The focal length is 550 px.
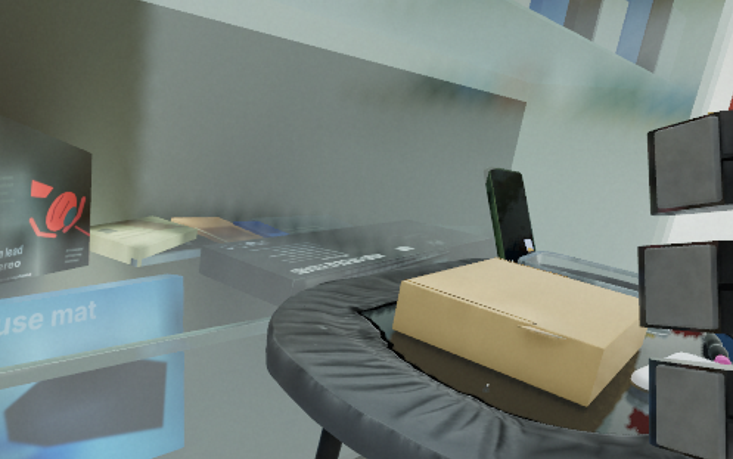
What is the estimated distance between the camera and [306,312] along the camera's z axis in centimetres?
47.7

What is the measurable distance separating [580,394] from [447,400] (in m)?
0.10

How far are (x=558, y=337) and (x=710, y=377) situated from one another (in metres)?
0.23

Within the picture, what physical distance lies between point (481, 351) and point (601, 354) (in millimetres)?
83

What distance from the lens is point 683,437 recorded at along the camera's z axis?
18.6 centimetres

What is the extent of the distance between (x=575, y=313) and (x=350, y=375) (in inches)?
8.09

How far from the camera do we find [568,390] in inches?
16.10

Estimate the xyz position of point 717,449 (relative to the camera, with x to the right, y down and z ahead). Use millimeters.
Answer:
(103, 65, 177)

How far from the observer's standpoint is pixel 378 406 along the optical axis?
0.34m

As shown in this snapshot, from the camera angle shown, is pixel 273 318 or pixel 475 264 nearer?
pixel 273 318

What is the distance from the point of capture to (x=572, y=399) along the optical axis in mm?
408

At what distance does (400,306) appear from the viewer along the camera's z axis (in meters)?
0.48

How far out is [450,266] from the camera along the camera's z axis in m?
0.75

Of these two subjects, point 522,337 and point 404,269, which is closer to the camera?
point 522,337

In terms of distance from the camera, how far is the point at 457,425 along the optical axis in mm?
334

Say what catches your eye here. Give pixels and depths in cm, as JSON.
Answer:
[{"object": "brown cardboard box", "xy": [552, 332], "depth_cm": 41.3}, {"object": "black phone", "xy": [518, 219], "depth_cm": 82.8}]

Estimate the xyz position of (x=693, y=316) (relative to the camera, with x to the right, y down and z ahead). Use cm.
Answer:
(10.2, 2.8, 18.9)

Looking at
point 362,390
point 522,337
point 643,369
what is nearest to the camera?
point 362,390
